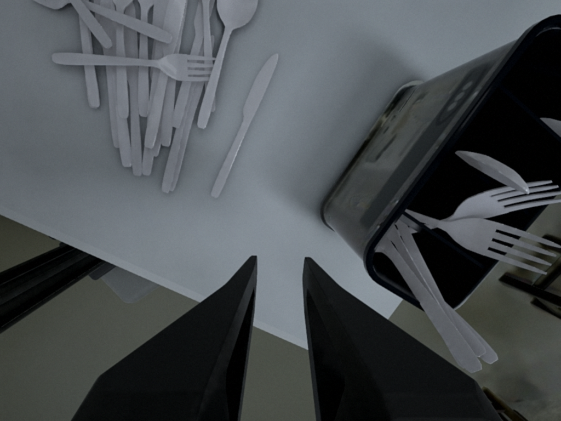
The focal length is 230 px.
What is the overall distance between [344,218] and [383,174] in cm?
5.0

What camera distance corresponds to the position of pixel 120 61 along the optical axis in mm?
218

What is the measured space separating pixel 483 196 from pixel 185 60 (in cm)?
27.4

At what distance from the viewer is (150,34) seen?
209 mm

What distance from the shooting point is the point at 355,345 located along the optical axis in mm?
50

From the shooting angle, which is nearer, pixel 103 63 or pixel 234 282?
pixel 234 282

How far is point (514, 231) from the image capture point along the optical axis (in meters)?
0.150

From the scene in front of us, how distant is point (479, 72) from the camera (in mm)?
154

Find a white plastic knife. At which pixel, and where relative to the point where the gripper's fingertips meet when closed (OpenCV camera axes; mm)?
[262, 81], offset (-18, -160, 126)

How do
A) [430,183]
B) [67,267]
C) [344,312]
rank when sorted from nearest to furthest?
[344,312] < [430,183] < [67,267]

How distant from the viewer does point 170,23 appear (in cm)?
22.0

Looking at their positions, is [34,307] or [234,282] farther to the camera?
[34,307]

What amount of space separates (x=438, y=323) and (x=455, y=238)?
6.3cm

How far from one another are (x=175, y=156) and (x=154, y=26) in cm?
11.4

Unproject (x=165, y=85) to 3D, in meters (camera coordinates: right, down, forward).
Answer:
(-0.114, -0.124, 0.231)

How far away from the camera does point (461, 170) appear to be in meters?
0.152

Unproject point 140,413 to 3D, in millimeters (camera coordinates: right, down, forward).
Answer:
(-21, 30, 35)

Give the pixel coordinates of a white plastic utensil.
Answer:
(112, 98)

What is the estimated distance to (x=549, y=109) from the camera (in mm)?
176

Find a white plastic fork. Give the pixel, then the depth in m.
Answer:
(121, 80), 0.228 m
